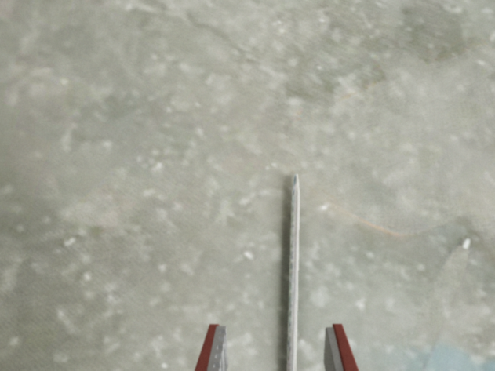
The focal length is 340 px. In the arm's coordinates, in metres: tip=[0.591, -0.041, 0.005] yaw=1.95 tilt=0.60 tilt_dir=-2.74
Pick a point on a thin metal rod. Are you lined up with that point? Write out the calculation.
Thin metal rod: pixel (295, 211)
Spot straight below the gripper: (275, 322)
Error right in the image: about 0.012 m
Error up in the image: about 0.068 m
Image right, in the arm's axes = (cos(yaw), sin(yaw)) = (cos(1.95), sin(1.95)) = (-0.370, 0.929)
Image up, in the arm's axes = (-sin(yaw), cos(yaw)) = (-0.929, -0.370)
Move = error right * image right + error up * image up = 0.012 * (-0.370, 0.929) + 0.068 * (-0.929, -0.370) = (-0.068, -0.014) m
Goal = tip + move = (0.591, -0.041) + (-0.068, -0.014) = (0.523, -0.055) m
Length of the move = sqrt((-0.068)^2 + (-0.014)^2) = 0.069 m
Lined up (within 0.02 m)? 0.069 >= 0.02, so no
